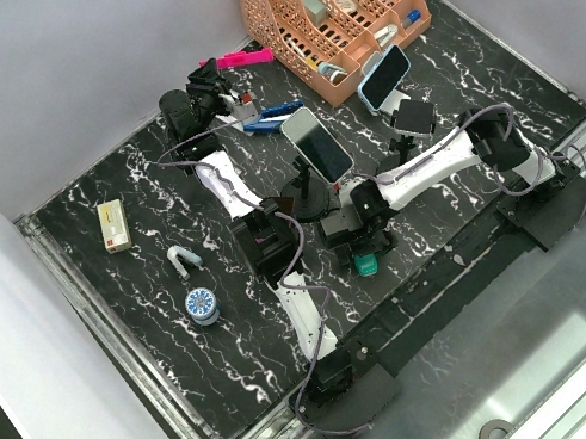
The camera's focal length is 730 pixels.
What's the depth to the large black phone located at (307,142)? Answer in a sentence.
That's 1.37 m.
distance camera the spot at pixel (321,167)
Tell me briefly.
About 1.37 m from the camera.
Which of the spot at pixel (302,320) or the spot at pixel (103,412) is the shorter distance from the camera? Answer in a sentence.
The closer one is the spot at pixel (103,412).
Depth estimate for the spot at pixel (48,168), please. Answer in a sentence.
It's roughly 1.65 m from the lens.
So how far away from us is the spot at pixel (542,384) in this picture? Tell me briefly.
Maybe 1.47 m.
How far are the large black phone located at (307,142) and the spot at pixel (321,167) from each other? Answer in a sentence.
My estimate is 0.05 m.
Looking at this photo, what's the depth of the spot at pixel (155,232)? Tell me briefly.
Looks like 1.65 m.
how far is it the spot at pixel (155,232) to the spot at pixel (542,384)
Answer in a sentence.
They're about 0.88 m apart.
